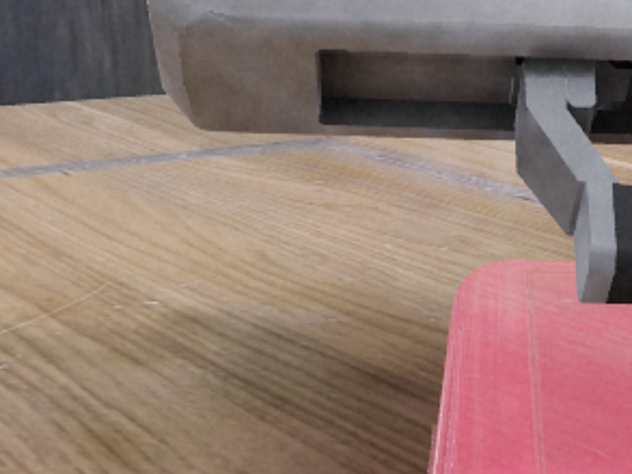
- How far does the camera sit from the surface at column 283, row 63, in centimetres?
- 27.1 cm.
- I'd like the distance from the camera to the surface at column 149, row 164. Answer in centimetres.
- 70.9 cm.
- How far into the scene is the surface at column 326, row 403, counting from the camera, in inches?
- 14.5 in.
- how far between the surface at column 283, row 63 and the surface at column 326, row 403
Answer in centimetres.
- 12.7 cm.
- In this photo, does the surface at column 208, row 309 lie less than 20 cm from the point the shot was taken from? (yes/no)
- No.
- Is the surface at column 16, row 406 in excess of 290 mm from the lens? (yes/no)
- Yes.
